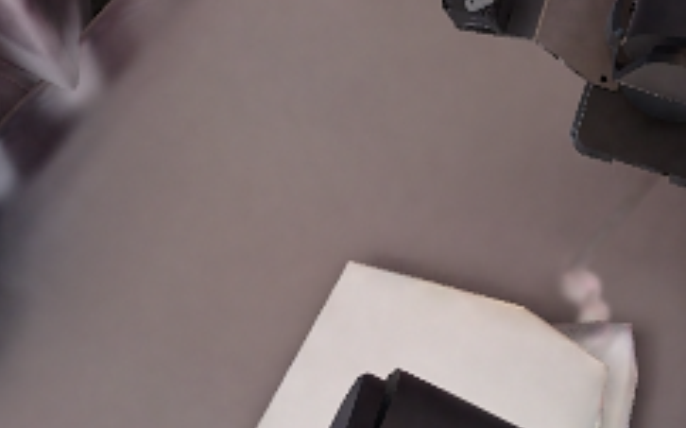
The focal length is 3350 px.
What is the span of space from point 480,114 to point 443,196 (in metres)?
0.048

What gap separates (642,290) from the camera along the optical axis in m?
1.632

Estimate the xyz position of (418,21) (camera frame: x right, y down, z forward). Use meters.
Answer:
(0.038, -0.098, 1.712)

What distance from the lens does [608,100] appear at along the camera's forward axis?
4.815ft

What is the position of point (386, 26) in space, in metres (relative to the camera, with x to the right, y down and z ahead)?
(0.022, -0.096, 1.714)

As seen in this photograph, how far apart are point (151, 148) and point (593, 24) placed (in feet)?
1.035

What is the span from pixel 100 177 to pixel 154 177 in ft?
0.091

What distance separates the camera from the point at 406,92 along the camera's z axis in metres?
1.696

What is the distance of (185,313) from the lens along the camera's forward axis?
1664 mm

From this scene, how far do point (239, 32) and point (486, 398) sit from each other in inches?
9.88

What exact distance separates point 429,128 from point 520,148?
0.048 metres

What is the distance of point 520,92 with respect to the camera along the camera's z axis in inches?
66.40

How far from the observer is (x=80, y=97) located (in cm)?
172.4

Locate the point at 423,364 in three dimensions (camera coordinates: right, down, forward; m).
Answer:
(0.039, 0.072, 1.614)

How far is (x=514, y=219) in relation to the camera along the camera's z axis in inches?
65.27

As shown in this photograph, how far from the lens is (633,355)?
160.3 cm

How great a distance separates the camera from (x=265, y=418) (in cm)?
161.8

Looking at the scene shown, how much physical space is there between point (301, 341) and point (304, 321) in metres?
0.011
